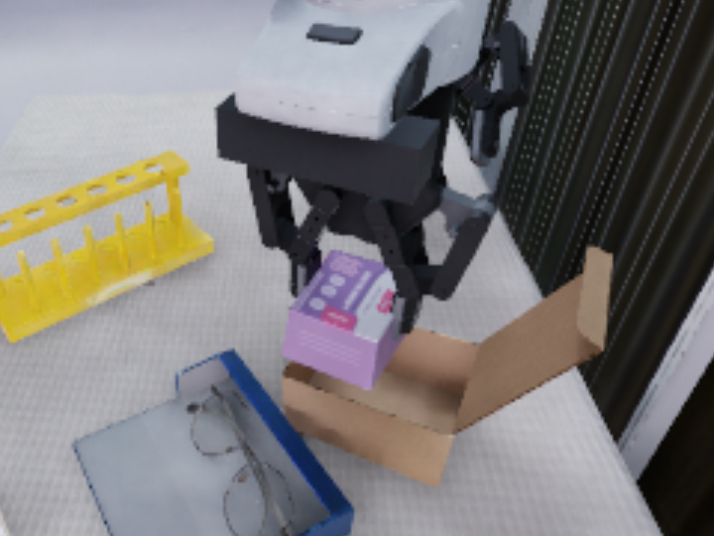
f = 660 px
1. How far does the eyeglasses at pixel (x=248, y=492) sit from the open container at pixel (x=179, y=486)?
Around 5.1 centimeters
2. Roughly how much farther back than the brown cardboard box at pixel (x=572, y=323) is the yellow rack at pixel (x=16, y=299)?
Around 13.1 centimeters
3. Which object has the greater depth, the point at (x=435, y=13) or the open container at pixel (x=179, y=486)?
The open container at pixel (x=179, y=486)
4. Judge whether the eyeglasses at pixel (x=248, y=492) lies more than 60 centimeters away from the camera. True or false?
False
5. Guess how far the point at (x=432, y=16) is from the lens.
Around 27.0 centimeters
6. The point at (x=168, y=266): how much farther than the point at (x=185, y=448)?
Around 14.7 centimeters
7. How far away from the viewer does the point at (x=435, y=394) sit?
Around 53.2 centimeters
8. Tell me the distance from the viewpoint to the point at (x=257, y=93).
Around 25.9 centimeters
